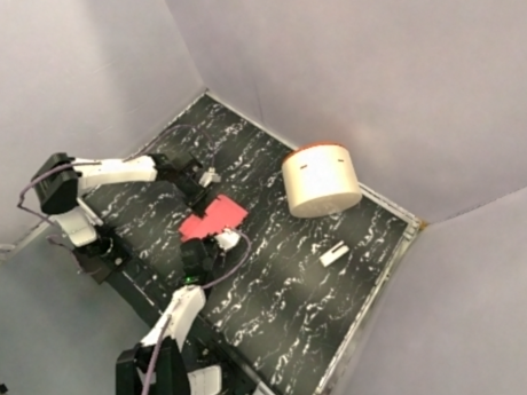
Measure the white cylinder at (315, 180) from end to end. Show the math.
Real span ≈ 22.8 cm
Edge pixels: (285, 188), (353, 171)
Span in pixels = √((353 - 285)² + (188 - 171)²) = 70 px
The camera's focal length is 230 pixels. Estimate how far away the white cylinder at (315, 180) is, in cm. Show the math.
Distance from the camera = focal length · real span / span in pixels = 230 · 22.8 / 70 = 74.9 cm
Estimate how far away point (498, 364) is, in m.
0.307
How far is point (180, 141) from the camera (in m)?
1.029
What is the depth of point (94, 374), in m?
0.713
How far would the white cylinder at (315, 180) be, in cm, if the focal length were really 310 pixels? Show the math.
Distance from the camera = focal length · real span / span in pixels = 310 · 22.8 / 70 = 101.0 cm
